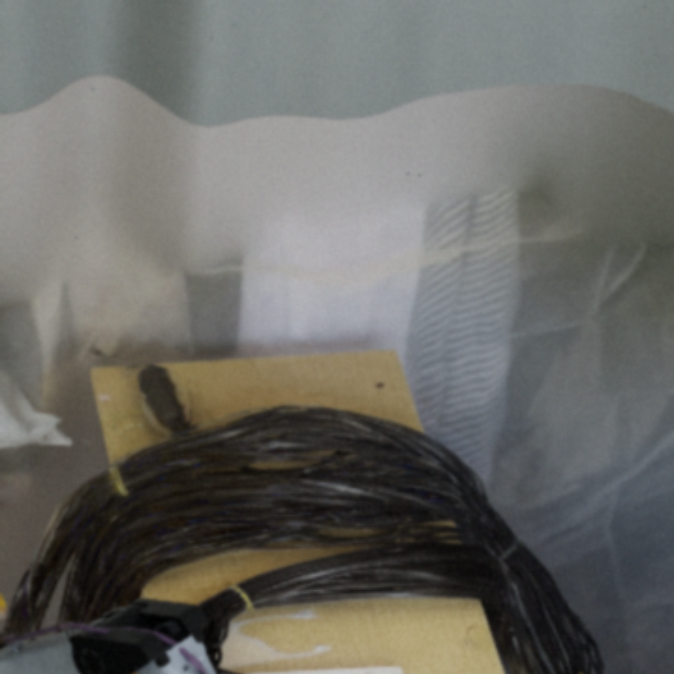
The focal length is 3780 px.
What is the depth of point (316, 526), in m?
4.588
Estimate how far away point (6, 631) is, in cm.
481.2
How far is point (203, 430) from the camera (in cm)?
468.7
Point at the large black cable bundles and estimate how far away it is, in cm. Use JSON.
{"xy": [436, 483], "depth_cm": 466.5}
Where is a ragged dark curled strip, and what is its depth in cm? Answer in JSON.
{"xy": [164, 412], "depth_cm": 477.4}
